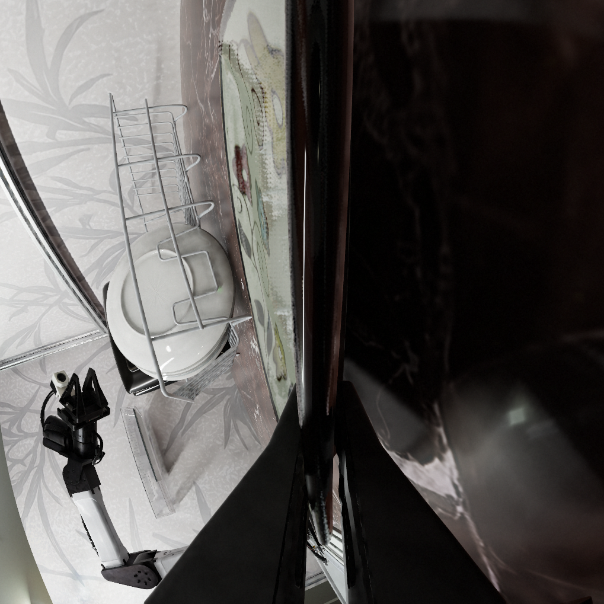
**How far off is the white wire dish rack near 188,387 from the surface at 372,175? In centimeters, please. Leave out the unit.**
36.0

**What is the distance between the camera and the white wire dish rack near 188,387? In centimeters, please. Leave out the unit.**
38.9

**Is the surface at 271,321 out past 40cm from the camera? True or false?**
false

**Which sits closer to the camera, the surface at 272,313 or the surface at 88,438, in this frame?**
surface at 272,313

